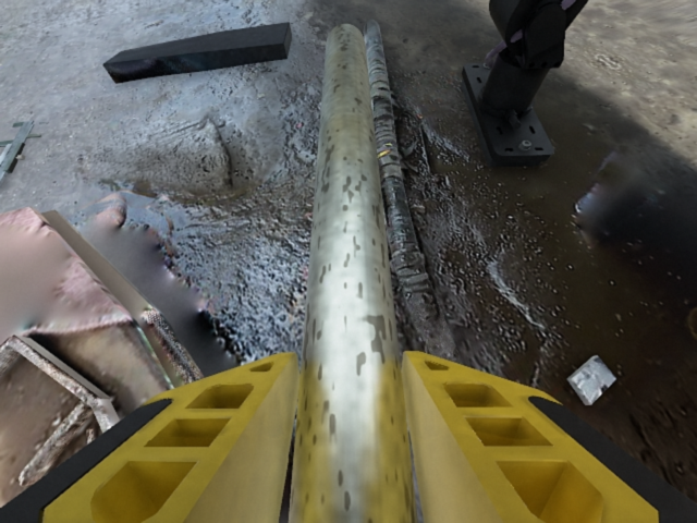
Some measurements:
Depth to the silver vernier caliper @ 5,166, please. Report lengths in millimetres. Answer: Approx. 374 mm
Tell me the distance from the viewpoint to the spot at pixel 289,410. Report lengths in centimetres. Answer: Approx. 8.1 cm
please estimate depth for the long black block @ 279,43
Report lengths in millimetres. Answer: Approx. 462 mm
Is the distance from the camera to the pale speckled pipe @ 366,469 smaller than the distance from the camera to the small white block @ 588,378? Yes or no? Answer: Yes
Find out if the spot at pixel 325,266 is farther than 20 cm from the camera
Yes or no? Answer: No
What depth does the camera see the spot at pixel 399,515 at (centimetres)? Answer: Approx. 6.6 cm
